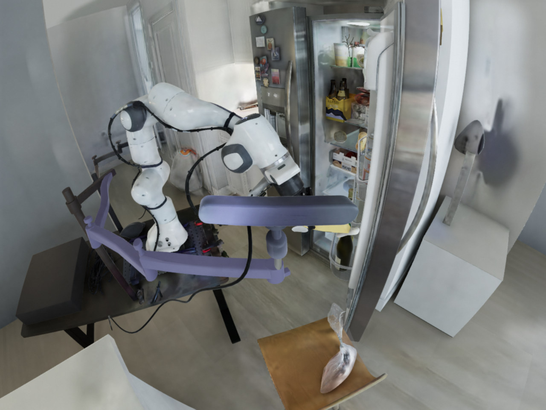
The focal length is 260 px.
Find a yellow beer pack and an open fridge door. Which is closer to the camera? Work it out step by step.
Yellow beer pack: pixel (344, 113), depth ~ 136.2 cm
Open fridge door: pixel (408, 116), depth ~ 58.5 cm
Comparison: 58.5 < 136.2
Closer: open fridge door
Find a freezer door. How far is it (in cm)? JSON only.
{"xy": [287, 32], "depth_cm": 111.4}
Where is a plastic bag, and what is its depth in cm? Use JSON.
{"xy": [341, 361], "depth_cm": 73.3}
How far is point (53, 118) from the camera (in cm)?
127.8
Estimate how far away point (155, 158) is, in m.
0.909
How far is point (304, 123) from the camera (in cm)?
140.8
